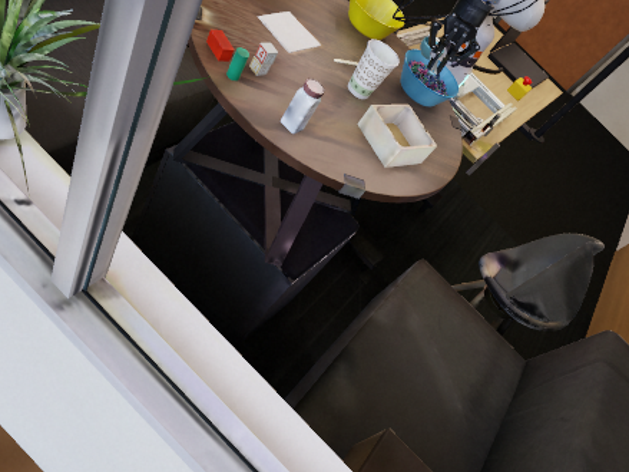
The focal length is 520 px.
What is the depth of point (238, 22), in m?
1.214
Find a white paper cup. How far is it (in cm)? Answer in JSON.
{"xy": [368, 65], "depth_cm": 120.7}
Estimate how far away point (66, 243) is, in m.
0.782
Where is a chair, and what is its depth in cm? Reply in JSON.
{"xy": [560, 277], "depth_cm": 201.5}
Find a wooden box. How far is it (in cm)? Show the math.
Position in the image: (389, 141)
Edges: (376, 104), (415, 163)
Span in the image = sqrt((415 - 376)^2 + (163 - 104)^2) = 71 px
Real span ≈ 16.2 cm
Distance = focal length * real span / span in the image = 520 * 16.2 / 71 = 118.6 cm
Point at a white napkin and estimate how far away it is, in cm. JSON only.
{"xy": [291, 40], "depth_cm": 126.6}
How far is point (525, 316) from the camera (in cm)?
215.5
